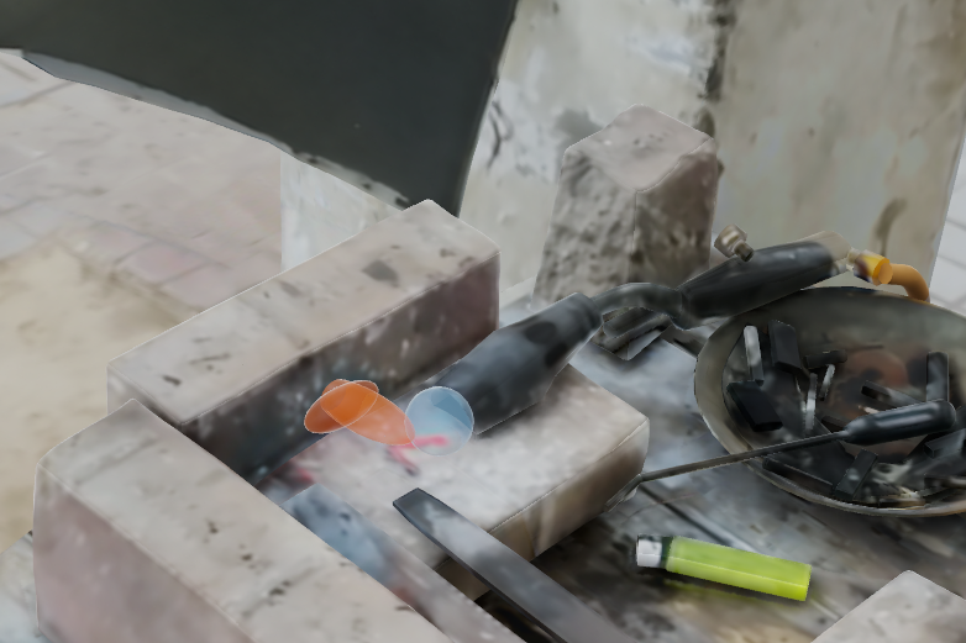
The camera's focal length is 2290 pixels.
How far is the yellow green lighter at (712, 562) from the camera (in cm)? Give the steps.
True span ≈ 8.1 cm
Opposite edges: (636, 546), (808, 583)
Apparent span = √((808 - 636)² + (583 - 546)²) = 176 px
Depth = focal length × true span / apparent span = 2290 × 8.1 / 176 = 105.4 cm
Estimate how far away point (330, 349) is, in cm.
103.3
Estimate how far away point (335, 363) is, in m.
1.040
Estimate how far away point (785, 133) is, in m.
1.347
